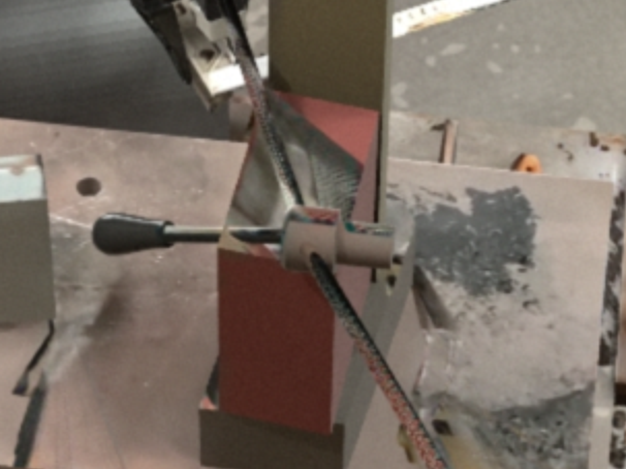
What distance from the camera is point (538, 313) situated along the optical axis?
223.6 centimetres

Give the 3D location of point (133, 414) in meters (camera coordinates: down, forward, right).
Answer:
(0.127, 2.168, -0.127)

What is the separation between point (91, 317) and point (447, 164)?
1.002ft

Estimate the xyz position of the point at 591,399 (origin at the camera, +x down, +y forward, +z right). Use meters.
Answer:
(0.117, 2.183, 0.198)

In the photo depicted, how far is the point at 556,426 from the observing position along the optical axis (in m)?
2.166

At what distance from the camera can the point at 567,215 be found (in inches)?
90.60

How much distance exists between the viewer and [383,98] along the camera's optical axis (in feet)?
6.666

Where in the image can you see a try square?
(453,3)

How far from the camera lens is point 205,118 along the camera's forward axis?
2.537m

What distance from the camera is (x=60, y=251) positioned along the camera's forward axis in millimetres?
2271

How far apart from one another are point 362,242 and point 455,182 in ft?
1.370

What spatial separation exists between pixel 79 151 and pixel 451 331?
12.97 inches

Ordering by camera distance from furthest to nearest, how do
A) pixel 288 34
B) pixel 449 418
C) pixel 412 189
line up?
pixel 412 189 → pixel 449 418 → pixel 288 34

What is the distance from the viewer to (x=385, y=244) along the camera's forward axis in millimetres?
1913

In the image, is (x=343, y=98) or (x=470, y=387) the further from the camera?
(x=470, y=387)

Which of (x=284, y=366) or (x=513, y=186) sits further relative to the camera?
(x=513, y=186)

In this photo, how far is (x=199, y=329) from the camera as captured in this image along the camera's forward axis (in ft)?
7.288

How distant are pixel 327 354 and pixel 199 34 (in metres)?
0.454
